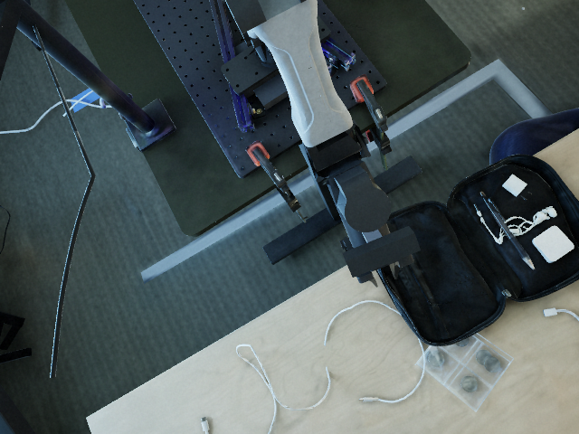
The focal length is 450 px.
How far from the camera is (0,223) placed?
6.159 feet

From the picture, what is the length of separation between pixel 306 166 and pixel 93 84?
1.202ft

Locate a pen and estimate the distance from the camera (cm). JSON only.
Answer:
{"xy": [499, 218], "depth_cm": 73.1}

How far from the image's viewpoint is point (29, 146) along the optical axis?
194.6cm

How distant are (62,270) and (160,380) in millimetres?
1171

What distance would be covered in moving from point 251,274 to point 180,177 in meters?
0.824

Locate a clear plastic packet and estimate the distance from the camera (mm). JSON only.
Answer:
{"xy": [473, 361], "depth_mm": 705}

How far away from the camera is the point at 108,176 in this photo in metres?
1.830

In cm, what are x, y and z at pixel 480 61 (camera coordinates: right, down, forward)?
(69.4, -56.2, 163.9)

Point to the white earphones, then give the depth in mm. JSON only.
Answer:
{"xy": [538, 219], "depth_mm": 721}

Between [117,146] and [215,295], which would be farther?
[117,146]

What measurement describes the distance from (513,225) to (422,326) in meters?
0.220

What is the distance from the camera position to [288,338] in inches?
30.47

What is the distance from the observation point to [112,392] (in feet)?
5.265

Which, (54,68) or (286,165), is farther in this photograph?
(54,68)

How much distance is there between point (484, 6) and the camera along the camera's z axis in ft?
5.544

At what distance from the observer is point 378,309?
2.484 ft

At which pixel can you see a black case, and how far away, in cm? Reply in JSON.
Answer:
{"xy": [469, 294], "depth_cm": 71.3}

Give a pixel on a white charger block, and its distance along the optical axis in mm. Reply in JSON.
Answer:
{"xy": [553, 237], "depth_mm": 701}

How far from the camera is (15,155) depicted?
6.396 ft

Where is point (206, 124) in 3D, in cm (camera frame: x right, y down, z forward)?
(-15.7, -17.5, 85.5)

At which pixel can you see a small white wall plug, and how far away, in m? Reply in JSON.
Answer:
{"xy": [512, 184], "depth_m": 0.734}

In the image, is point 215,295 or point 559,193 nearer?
point 559,193
